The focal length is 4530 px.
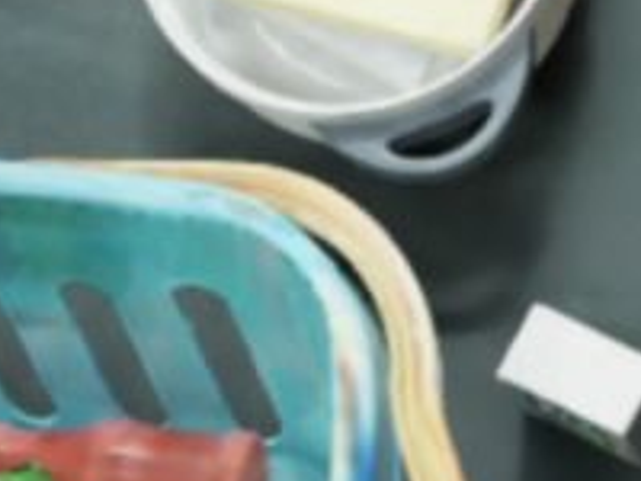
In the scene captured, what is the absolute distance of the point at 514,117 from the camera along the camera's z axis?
3.794 feet

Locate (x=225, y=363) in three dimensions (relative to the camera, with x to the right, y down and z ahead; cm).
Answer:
(-2.5, 3.3, 120.5)

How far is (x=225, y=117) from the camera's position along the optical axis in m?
1.22

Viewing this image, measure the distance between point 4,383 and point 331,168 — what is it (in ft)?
0.34

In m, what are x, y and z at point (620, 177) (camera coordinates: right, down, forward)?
(0.078, -0.016, 1.194)

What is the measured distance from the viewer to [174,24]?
1180 mm

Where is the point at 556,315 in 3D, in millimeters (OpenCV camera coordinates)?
(59, 19, 1149)

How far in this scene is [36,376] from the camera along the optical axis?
1216mm

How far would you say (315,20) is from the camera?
3.929 feet

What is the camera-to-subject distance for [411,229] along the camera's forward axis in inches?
47.37

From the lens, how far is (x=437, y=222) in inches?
47.33

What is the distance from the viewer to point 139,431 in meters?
1.18

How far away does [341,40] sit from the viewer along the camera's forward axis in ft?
3.92
